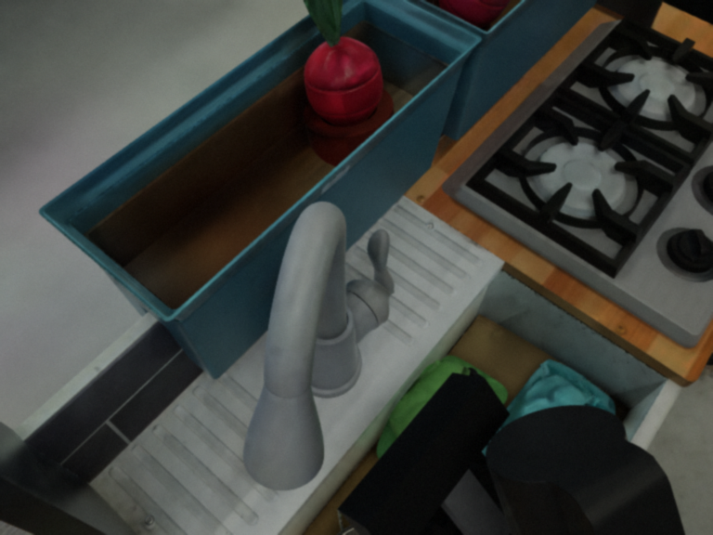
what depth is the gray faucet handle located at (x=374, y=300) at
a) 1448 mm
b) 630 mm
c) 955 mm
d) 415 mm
d) 415 mm
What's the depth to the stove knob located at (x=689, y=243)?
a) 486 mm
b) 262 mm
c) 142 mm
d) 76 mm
a) 486 mm
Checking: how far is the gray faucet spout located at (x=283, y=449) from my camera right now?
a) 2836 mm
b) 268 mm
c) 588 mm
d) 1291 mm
b) 268 mm
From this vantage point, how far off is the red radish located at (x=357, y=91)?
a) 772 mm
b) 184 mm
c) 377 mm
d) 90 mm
c) 377 mm
